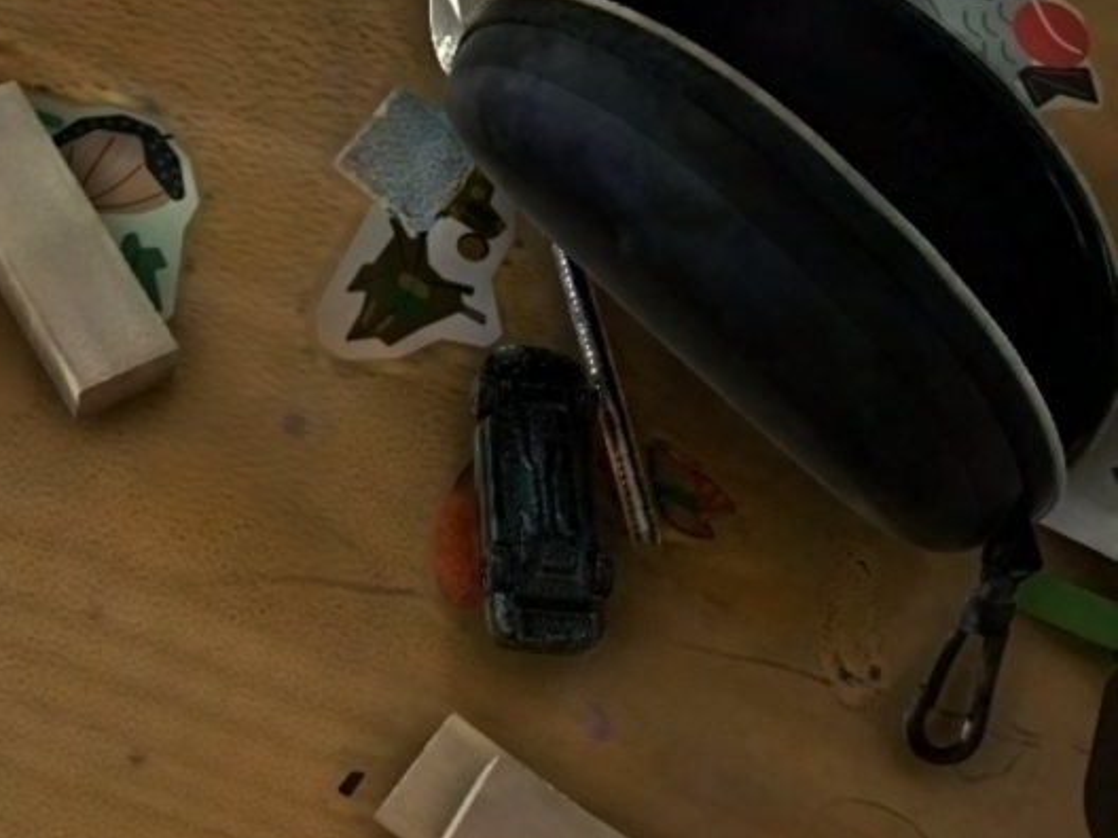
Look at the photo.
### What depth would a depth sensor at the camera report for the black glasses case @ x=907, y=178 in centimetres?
43.5 centimeters

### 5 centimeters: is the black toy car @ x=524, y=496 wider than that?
no

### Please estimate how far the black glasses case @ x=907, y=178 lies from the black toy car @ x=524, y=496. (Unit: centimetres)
12.8 centimeters

